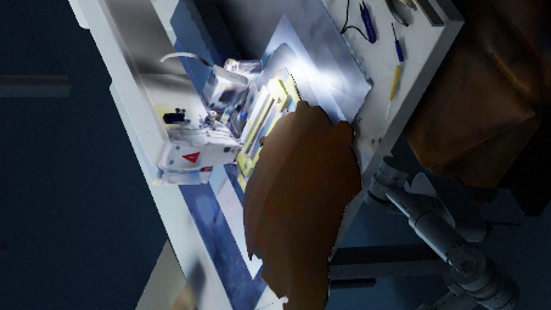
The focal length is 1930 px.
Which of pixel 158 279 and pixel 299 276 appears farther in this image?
pixel 158 279

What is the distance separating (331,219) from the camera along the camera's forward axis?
443.1 cm

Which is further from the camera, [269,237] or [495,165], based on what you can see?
[269,237]

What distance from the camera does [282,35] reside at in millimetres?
4623

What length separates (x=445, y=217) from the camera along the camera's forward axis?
3611 mm

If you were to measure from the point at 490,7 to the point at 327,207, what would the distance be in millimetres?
647

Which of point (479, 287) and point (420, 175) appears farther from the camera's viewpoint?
point (420, 175)

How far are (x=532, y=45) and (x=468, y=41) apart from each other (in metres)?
0.180

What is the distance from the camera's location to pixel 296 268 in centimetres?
453.2

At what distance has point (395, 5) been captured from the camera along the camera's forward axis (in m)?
4.207

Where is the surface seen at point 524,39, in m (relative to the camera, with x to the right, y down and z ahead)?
(0.515, -0.239, 3.995)

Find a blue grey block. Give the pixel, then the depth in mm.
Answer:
[212,43], 4795 mm

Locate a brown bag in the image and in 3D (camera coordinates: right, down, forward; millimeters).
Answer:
(550,50), at (558, -212, 3923)

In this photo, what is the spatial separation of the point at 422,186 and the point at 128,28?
1341 millimetres

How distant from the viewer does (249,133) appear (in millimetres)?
4733

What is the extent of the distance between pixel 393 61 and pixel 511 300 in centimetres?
103.8

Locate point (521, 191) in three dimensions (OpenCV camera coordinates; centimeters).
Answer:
(63.0, 9.4, 495.5)

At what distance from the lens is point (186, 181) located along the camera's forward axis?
4.680 m

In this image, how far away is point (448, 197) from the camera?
3.646 metres
